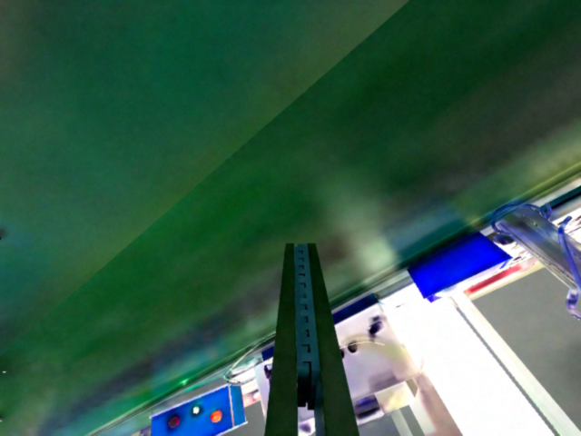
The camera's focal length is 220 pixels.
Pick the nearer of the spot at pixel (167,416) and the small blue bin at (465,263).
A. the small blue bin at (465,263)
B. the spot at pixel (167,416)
A.
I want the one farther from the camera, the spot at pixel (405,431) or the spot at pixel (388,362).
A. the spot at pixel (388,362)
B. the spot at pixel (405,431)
B.
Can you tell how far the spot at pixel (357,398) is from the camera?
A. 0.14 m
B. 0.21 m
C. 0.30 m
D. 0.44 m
D.
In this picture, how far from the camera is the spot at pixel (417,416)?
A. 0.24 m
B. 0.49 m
B.
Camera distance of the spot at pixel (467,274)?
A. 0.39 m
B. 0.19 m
A.
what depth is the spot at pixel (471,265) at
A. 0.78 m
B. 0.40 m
B.
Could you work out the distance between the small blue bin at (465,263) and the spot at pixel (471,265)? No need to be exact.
0.01 m
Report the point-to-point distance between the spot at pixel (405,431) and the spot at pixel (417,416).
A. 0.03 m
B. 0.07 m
B.
